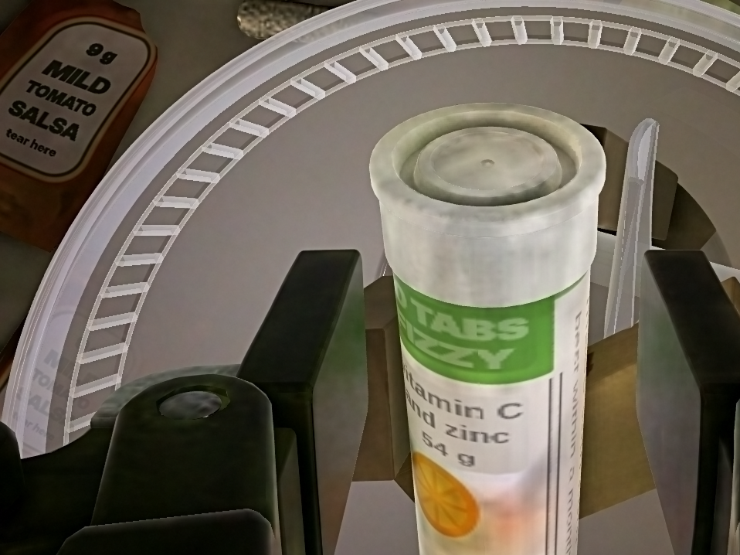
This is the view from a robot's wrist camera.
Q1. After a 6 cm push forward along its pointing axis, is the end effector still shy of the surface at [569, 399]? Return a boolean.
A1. false

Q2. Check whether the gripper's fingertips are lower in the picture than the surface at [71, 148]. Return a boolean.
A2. true

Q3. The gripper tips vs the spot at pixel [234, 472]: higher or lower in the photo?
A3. higher

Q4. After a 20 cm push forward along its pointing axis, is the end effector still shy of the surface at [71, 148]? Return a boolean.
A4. false

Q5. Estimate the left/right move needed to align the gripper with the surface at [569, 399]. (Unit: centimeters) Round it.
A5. 1 cm right

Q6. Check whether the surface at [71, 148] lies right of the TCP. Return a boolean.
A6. false

